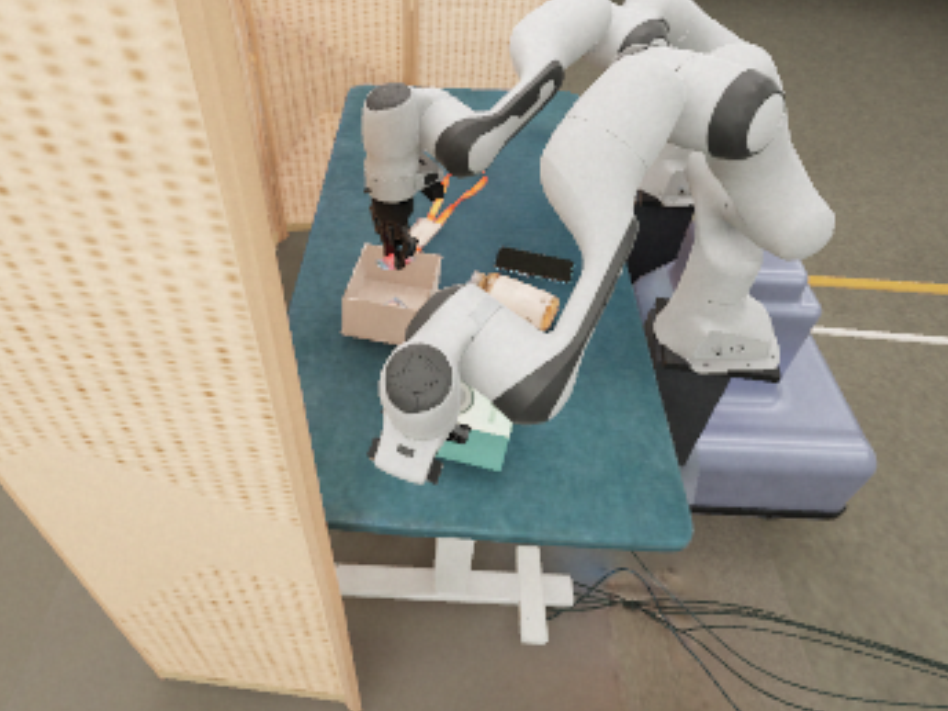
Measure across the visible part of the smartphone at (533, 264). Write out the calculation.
Real size ≈ 16.5 cm
Opposite edges: (496, 257), (572, 272)
Apparent size = √((572 - 496)² + (272 - 257)²) = 77 px
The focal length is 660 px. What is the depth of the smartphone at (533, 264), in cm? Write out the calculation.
Distance from the camera = focal length × real size / apparent size = 660 × 16.5 / 77 = 141.4 cm
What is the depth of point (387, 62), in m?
2.187
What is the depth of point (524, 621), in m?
1.545
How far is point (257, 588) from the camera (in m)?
1.053
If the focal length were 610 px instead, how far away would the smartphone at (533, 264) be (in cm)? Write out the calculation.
Distance from the camera = focal length × real size / apparent size = 610 × 16.5 / 77 = 130.7 cm
